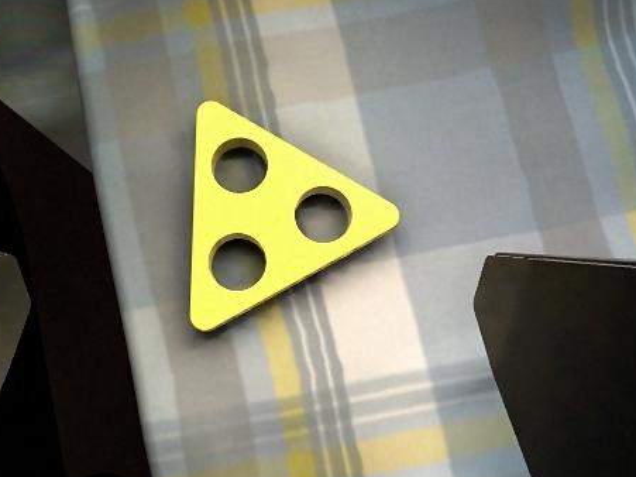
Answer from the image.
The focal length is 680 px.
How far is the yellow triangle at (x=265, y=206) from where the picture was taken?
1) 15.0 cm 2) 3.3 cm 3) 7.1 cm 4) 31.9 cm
1
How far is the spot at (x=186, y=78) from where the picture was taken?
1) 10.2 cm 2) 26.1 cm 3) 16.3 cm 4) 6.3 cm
3
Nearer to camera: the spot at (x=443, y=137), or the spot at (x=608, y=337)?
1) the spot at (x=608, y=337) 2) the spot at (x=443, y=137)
1
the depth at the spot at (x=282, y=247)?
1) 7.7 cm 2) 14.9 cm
2
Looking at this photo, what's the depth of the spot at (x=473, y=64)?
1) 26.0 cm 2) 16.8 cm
2
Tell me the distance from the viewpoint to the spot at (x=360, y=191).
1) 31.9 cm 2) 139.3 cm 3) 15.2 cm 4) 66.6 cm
3
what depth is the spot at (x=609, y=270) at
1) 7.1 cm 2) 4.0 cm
1
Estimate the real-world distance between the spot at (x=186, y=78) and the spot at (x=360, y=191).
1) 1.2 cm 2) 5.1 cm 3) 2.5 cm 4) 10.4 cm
2
